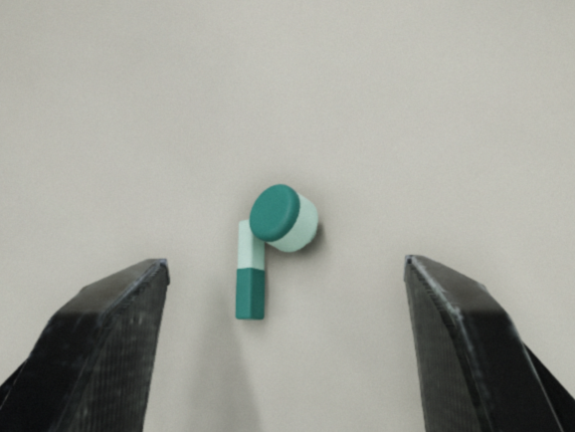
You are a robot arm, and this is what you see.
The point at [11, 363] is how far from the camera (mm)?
123 mm

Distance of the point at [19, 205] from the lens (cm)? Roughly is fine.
13 cm

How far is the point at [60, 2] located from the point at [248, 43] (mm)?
55 mm

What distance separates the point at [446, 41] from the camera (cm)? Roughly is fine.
14 cm

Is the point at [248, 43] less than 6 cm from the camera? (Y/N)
N

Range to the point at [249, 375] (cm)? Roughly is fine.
12 cm

